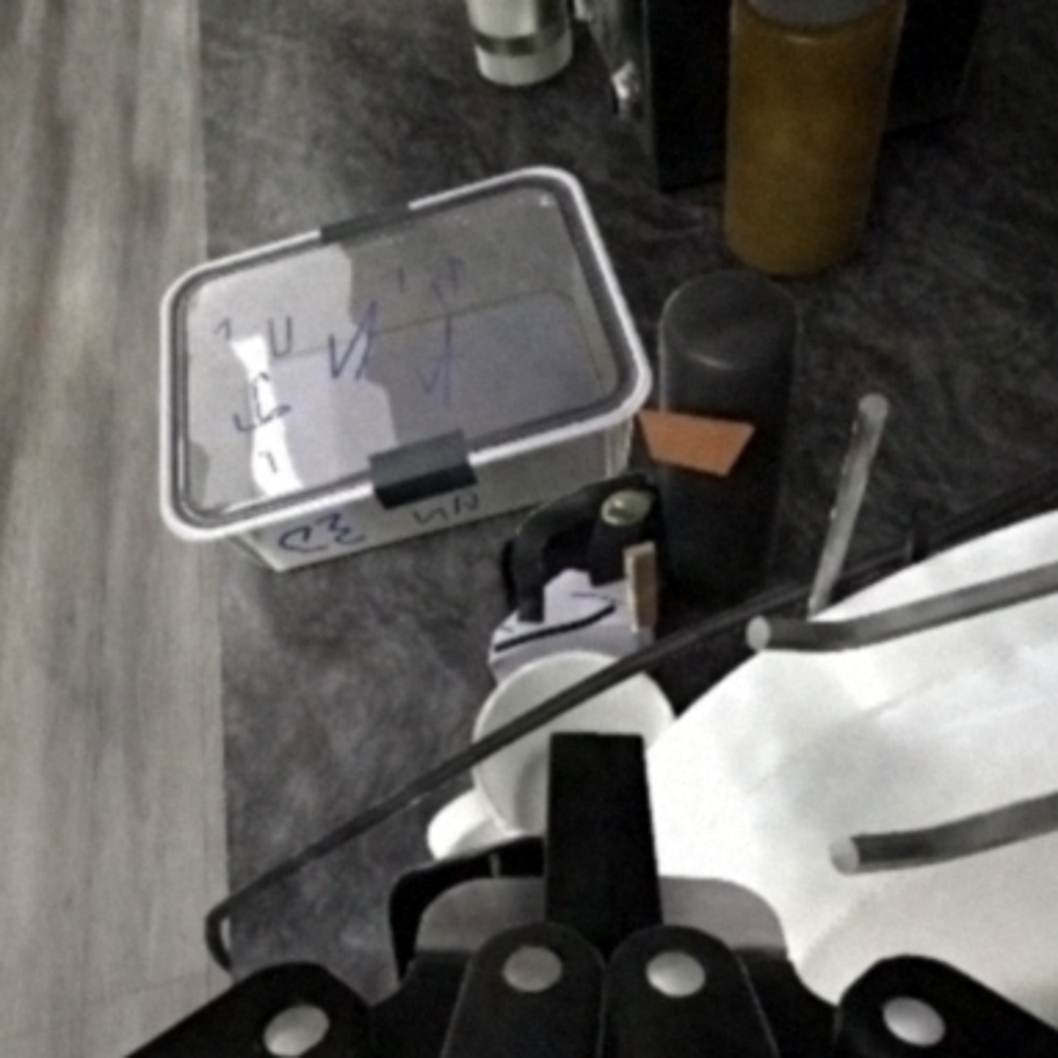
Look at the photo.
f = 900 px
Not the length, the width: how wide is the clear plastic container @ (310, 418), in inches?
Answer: I'd estimate 11 inches.
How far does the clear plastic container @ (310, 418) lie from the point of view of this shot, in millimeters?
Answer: I'd estimate 498 millimeters.
